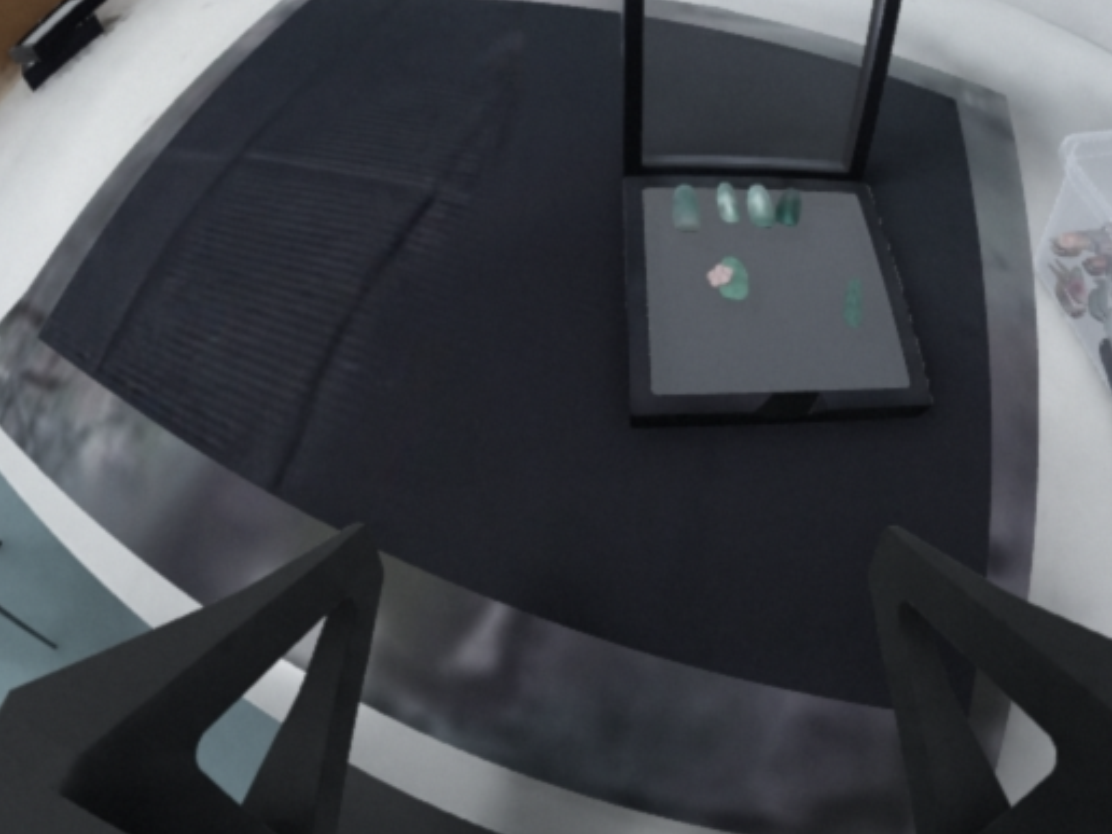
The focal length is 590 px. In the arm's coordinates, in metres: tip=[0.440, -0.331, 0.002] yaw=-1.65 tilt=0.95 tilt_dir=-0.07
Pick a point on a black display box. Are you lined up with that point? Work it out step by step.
Black display box: pixel (791, 76)
Going straight down, the gripper lands at: (627, 585)
Error right in the picture ≈ 0.054 m
Error up in the picture ≈ 0.150 m
Picture right, in the arm's axes = (cos(yaw), sin(yaw)) = (cos(-1.65), sin(-1.65)) = (-0.079, -0.997)
Picture up, in the arm's axes = (-sin(yaw), cos(yaw)) = (0.997, -0.079)
Move = error right × picture right + error up × picture up = 0.054 × (-0.079, -0.997) + 0.150 × (0.997, -0.079) = (0.145, -0.066) m
Goal = tip + move = (0.440, -0.331) + (0.145, -0.066) = (0.585, -0.397) m
Distance to move = √(0.145² + (-0.066)²) = 0.159 m
Lined up (within 0.02 m)? 0.159 ≥ 0.02, so no
